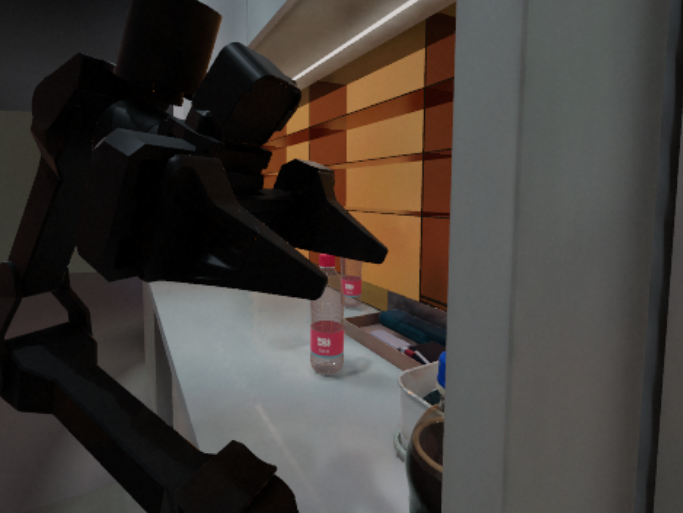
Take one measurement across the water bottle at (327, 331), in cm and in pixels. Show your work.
Actual span ≈ 19.7 cm
Edge pixels: (327, 267), (327, 374)
Span in the image = 374 - 267 = 107 px
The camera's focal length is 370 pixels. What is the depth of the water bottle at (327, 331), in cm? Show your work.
Distance from the camera = focal length · actual span / span in the image = 370 · 19.7 / 107 = 68.1 cm
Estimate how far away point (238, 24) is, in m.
1.049
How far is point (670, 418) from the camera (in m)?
0.103
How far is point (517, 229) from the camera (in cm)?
8.4
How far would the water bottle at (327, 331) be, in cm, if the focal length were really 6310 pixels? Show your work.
Distance from the camera = focal length · actual span / span in the image = 6310 · 19.7 / 107 = 1161.7 cm
